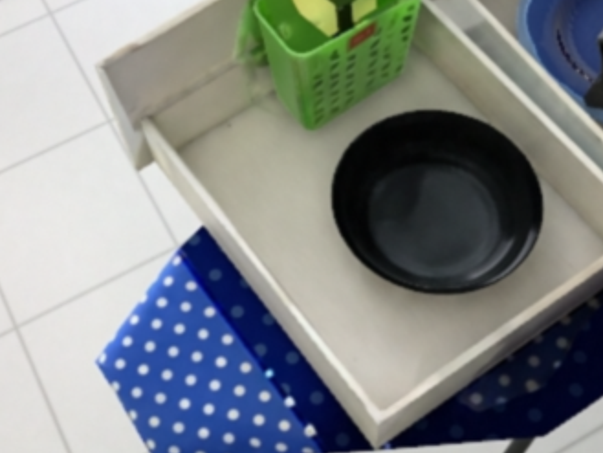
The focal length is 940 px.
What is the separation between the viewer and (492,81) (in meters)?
0.956

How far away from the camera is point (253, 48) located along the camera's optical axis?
972mm

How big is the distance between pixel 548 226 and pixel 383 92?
0.755ft

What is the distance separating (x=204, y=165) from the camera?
997 mm

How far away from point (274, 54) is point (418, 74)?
18.9cm

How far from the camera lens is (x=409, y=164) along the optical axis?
3.208 feet

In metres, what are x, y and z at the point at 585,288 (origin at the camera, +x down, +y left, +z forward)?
(0.057, -0.260, 0.871)

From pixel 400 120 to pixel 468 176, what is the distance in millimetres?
92

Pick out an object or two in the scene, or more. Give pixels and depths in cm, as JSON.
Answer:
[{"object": "black fork", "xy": [345, 6], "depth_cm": 94.4}, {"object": "black bowl", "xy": [468, 224], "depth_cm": 94.8}]

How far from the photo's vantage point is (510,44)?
0.961 meters

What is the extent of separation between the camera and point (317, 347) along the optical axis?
0.821 m

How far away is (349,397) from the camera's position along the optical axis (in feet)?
2.713

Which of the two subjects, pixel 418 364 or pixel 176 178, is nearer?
pixel 418 364

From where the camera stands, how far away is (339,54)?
0.907 metres

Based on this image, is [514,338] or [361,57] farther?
[361,57]

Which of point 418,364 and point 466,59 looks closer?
point 418,364

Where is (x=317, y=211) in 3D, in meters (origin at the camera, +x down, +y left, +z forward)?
(-0.015, -0.017, 0.966)

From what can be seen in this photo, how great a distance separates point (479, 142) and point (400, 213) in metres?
0.107
